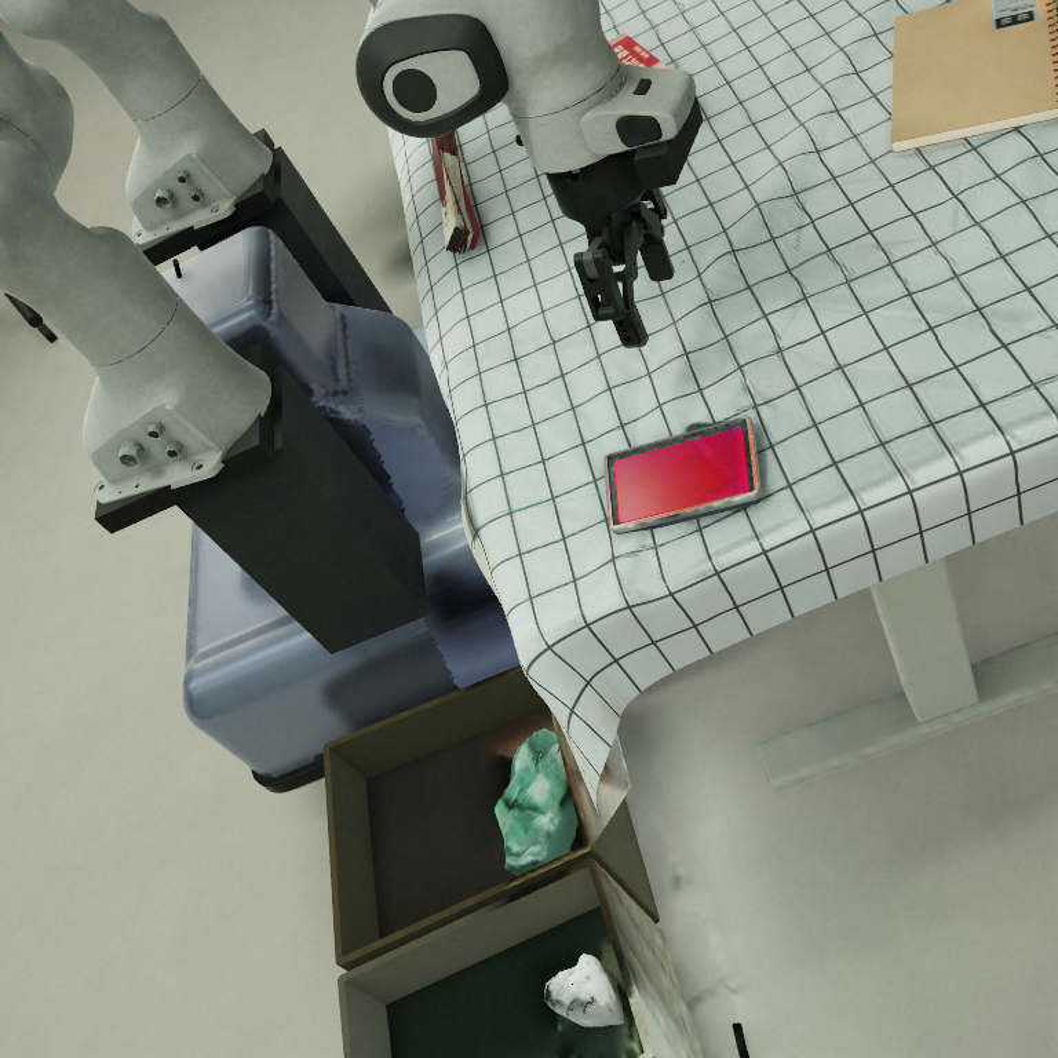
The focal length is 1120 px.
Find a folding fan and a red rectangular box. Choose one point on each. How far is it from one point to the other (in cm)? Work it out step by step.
Folding fan: at (449, 183), depth ≈ 129.1 cm
Red rectangular box: at (708, 470), depth ≈ 89.6 cm
Gap in the image plane ≈ 42.1 cm
Depth gap = 129.1 − 89.6 = 39.5 cm
Distance = √(gap in the image plane² + depth gap²) = √(42.1² + 39.5²) = 57.7 cm
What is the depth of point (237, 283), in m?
1.351
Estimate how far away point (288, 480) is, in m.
1.207
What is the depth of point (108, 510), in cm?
118.4
